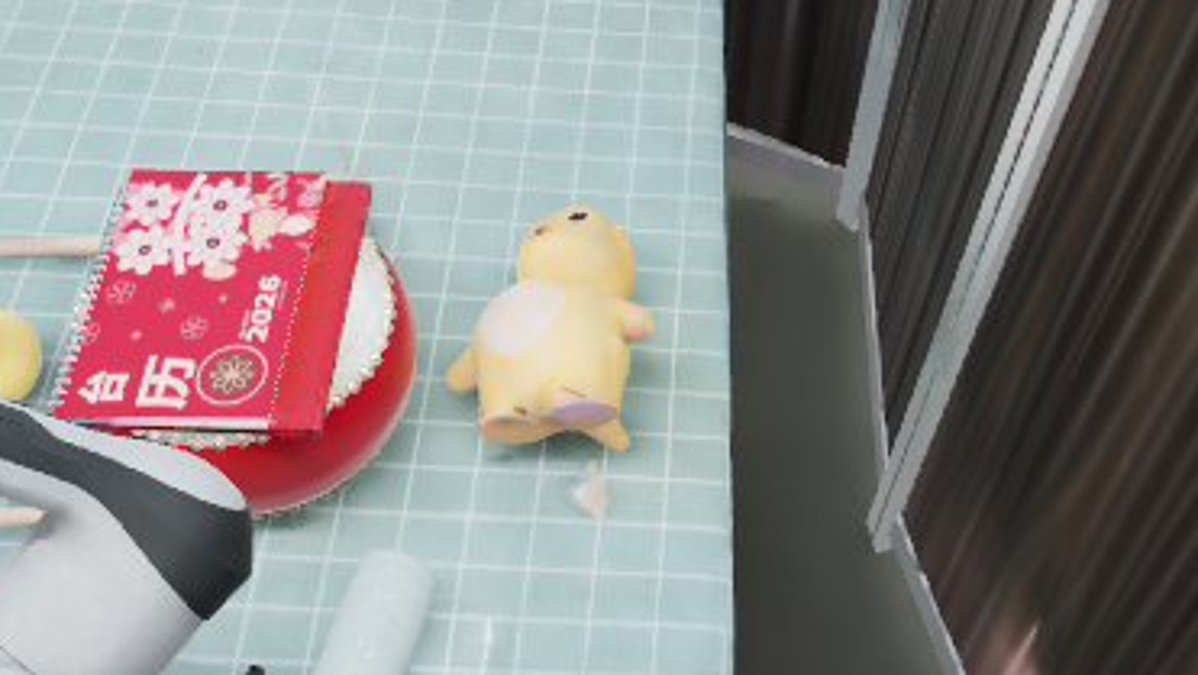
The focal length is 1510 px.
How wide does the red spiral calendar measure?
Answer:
185 millimeters
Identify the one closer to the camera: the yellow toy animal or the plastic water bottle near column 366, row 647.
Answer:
the plastic water bottle
